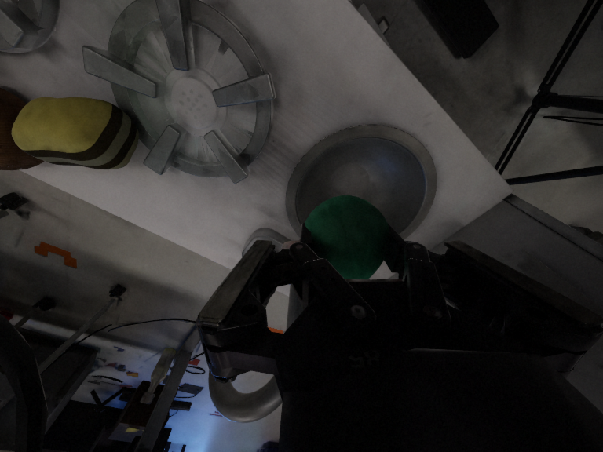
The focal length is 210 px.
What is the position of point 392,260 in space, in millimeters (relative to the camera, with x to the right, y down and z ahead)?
(60, 23, 140)

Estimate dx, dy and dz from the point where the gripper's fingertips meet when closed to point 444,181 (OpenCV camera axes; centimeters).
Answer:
(11.8, -5.2, 5.3)

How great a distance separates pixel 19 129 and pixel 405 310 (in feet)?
0.907

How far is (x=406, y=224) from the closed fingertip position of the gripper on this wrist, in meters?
0.128

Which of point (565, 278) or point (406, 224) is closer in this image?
point (565, 278)

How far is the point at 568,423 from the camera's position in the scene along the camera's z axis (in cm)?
3.1

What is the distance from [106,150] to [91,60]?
62 mm

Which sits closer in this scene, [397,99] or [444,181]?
[397,99]

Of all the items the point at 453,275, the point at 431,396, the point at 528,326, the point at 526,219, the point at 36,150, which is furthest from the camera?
the point at 526,219

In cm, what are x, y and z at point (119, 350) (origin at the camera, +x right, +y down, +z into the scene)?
(-123.0, 84.2, 143.6)

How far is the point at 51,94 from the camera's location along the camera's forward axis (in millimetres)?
186

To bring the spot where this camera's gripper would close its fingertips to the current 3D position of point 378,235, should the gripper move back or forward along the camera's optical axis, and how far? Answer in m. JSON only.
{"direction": "back", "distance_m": 0.035}

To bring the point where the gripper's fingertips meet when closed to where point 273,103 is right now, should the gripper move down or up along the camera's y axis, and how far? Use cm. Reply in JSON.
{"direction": "up", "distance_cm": 11.3}

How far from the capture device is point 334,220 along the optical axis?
140 millimetres

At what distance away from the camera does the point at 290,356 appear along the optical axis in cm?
6.6

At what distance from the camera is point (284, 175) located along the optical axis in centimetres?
22.5

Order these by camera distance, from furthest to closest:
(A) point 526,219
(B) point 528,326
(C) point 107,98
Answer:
(A) point 526,219
(C) point 107,98
(B) point 528,326

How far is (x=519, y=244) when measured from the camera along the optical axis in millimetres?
204

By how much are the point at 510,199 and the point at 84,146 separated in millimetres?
391

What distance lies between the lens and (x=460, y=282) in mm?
121

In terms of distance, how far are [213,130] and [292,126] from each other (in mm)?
70

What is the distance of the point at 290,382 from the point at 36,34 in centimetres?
27.2

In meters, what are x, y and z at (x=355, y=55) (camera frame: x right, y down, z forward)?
(0.042, -0.134, 0.167)

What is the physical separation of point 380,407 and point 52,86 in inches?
12.21

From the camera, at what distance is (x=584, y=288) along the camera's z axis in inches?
6.22

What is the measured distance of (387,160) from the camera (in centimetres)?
25.5
